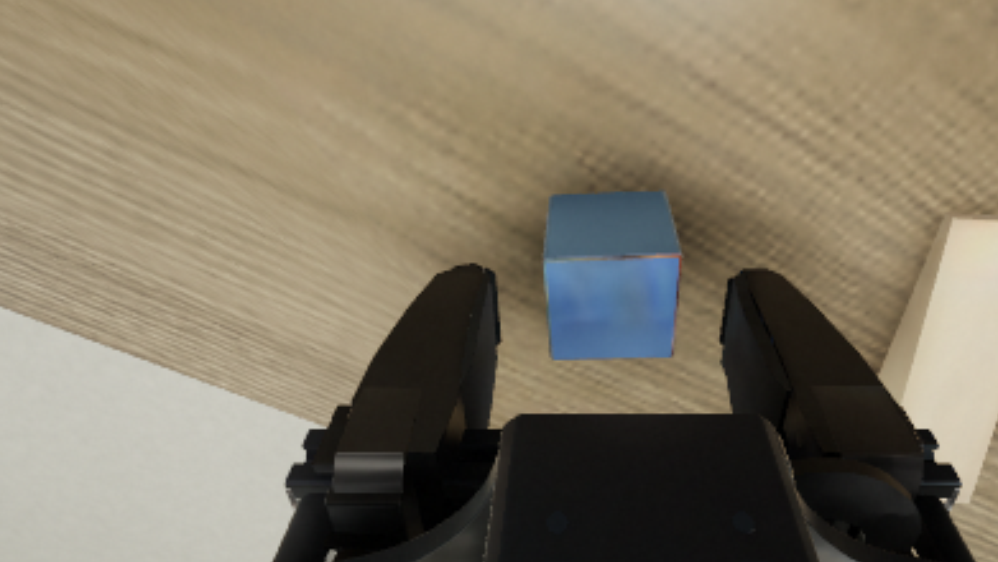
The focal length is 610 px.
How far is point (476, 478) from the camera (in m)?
0.090
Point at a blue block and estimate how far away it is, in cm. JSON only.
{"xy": [616, 246], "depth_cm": 13.2}
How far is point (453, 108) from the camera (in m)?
0.144
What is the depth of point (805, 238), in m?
0.161
